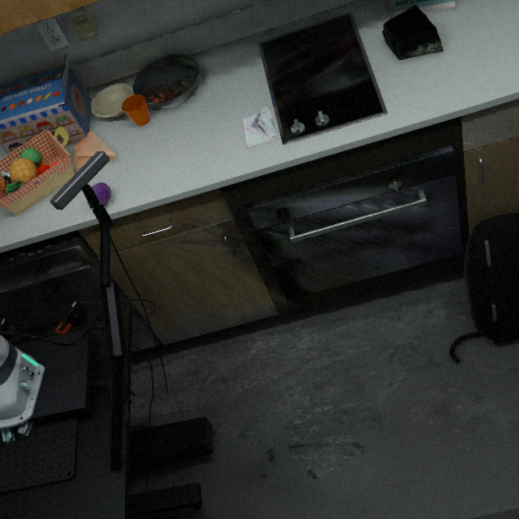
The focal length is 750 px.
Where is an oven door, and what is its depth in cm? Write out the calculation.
Position in the image: (360, 237)
Edge pixels: (272, 266), (458, 213)
Span in the image = sqrt((458 - 272)**2 + (266 - 213)**2) = 193 px
Real span ~ 63.4 cm
Distance = focal length * real span / span in the image = 750 * 63.4 / 193 = 246.4 cm
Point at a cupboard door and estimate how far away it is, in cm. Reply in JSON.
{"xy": [187, 301], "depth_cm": 268.4}
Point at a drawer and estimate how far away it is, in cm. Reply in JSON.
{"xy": [516, 111], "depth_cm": 213.2}
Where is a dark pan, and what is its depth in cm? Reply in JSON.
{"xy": [181, 86], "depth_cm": 248.7}
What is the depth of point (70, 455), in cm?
192.7
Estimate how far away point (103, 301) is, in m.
1.76
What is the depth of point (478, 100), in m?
2.09
